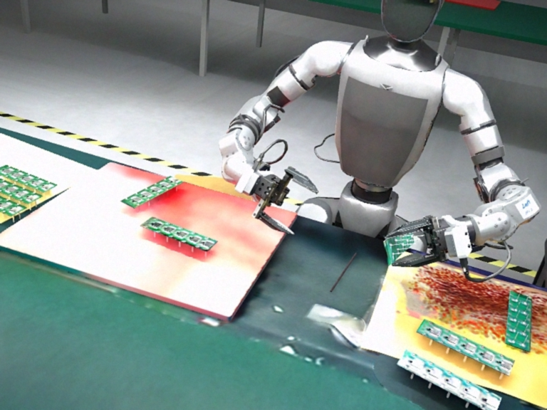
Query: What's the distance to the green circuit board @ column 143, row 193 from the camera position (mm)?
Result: The depth is 1219 mm.
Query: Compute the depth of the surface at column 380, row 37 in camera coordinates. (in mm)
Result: The surface at column 380, row 37 sits about 1146 mm away.
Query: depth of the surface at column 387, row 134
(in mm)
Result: 1153 mm.
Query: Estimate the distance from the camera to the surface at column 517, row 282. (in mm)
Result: The depth is 1150 mm.
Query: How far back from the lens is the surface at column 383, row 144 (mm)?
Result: Its depth is about 1174 mm.
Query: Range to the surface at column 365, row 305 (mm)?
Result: The camera is 1038 mm from the surface at column 365, row 305.
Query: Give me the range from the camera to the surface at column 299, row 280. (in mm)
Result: It's 1083 mm away.
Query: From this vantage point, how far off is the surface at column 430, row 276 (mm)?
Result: It's 1124 mm away.
